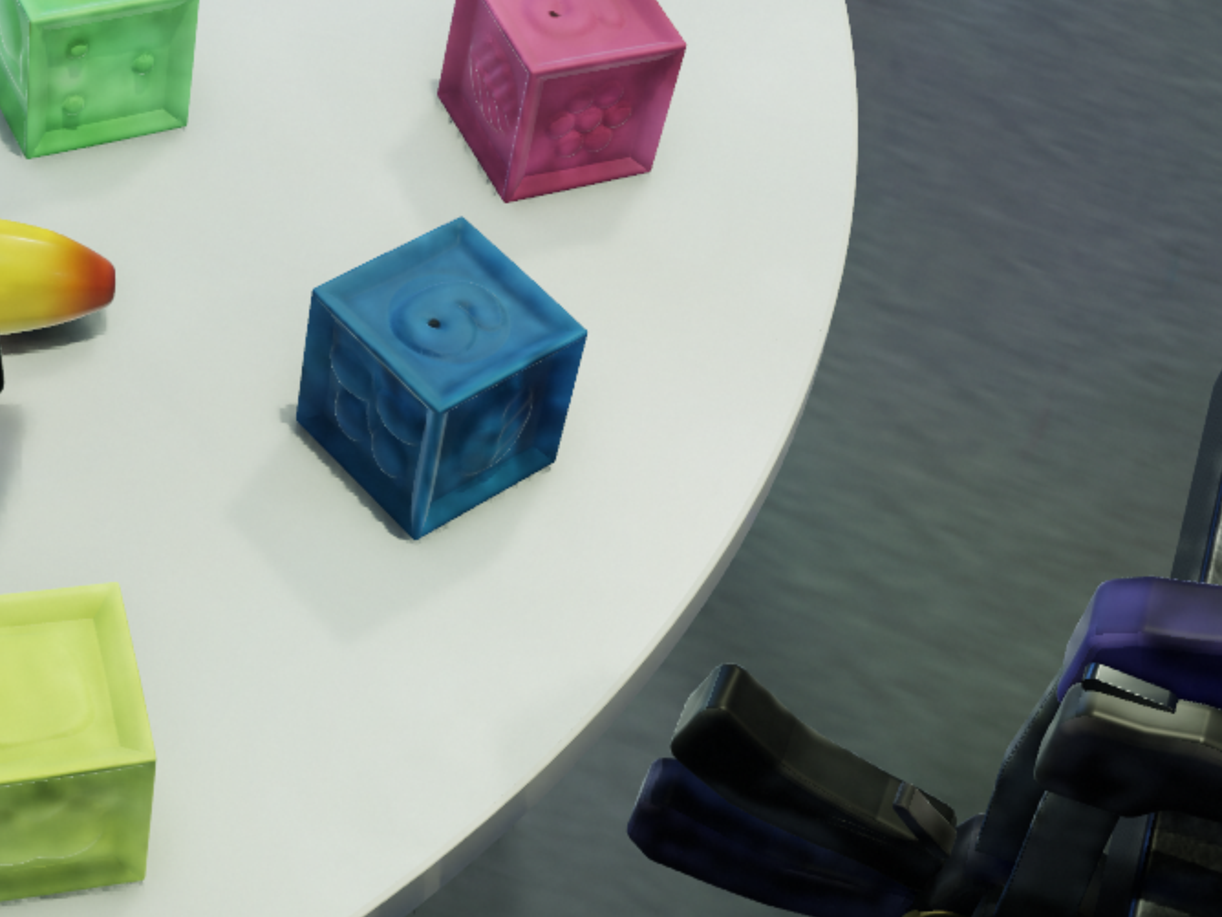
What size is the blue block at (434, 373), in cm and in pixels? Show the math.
Physical size ≈ 7.5 cm
Edges: (342, 466), (530, 278)
Size in the image = √((530 − 342)² + (466 − 278)²) = 266 px
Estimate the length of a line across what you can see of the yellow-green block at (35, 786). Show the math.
Physical size ≈ 7.5 cm
Edges: (8, 593), (51, 894)
Size in the image = √((51 − 8)² + (894 − 593)²) = 304 px
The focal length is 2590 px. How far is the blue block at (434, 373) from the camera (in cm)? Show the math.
Distance from the camera = focal length × physical size / size in the image = 2590 × 7.5 / 266 = 73.0 cm
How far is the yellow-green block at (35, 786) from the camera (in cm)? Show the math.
Distance from the camera = focal length × physical size / size in the image = 2590 × 7.5 / 304 = 63.9 cm
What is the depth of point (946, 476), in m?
1.785
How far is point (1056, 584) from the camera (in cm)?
173.5
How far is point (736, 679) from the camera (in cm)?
60.9
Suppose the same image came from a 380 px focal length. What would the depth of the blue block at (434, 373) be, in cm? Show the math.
Distance from the camera = focal length × physical size / size in the image = 380 × 7.5 / 266 = 10.7 cm
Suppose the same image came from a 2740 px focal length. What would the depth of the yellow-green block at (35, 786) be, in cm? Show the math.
Distance from the camera = focal length × physical size / size in the image = 2740 × 7.5 / 304 = 67.6 cm
